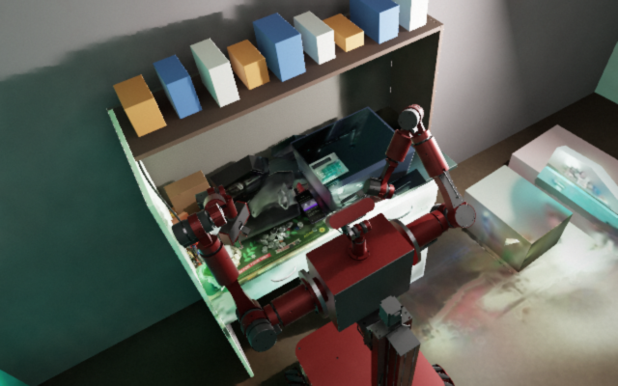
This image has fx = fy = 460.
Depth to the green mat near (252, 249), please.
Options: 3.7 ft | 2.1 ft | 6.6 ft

6.6 ft

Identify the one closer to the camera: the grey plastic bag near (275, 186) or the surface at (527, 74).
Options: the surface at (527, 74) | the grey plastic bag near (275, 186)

the grey plastic bag near (275, 186)

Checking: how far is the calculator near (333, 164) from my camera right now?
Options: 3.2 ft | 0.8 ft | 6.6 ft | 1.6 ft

6.6 ft

